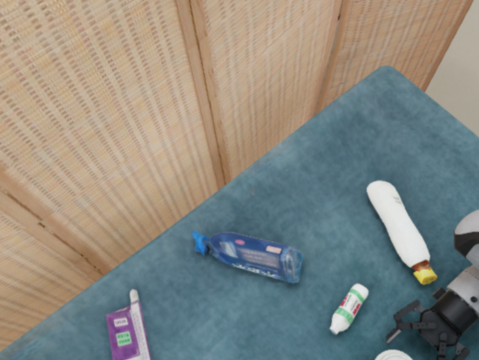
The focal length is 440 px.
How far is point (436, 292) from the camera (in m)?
0.92
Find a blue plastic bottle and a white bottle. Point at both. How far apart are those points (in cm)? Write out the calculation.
Blue plastic bottle: pixel (239, 246), depth ≈ 96.4 cm
White bottle: pixel (396, 221), depth ≈ 99.7 cm
Offset across the image ≈ 36.0 cm
Depth offset = 99.7 - 96.4 = 3.3 cm
Total distance = sqrt(offset across the image^2 + depth offset^2) = sqrt(36.0^2 + 3.3^2) = 36.2 cm
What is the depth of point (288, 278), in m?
0.96
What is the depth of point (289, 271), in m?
0.95
